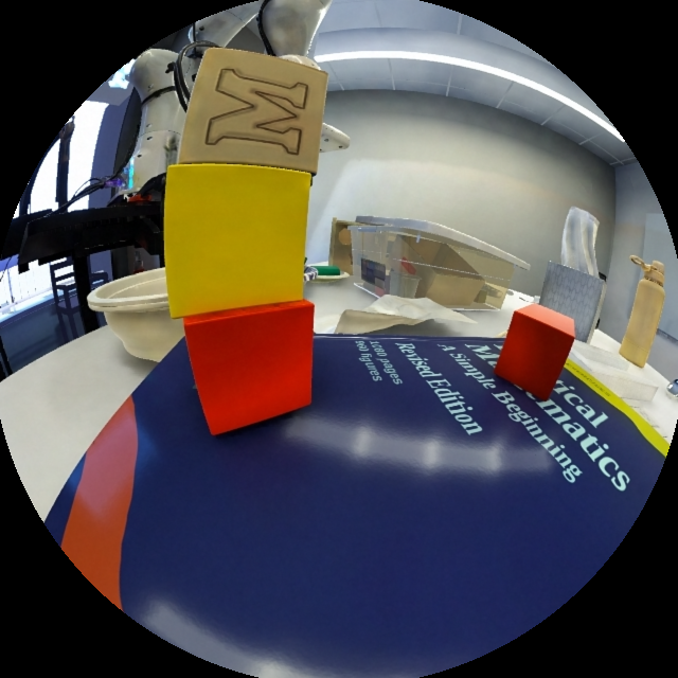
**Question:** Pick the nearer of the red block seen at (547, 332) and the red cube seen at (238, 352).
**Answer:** The red cube

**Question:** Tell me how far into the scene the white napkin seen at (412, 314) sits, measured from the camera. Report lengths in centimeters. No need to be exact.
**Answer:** About 25 cm

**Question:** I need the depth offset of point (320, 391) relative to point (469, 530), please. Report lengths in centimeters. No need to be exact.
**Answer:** About 4 cm

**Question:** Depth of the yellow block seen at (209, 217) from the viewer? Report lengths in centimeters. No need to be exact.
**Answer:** About 4 cm

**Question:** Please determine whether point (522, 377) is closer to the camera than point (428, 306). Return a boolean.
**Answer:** True

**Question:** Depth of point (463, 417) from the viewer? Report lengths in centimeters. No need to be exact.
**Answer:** About 7 cm

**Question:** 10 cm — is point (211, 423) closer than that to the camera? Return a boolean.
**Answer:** True

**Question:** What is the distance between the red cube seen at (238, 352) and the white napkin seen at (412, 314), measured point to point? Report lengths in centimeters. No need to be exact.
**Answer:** About 23 cm

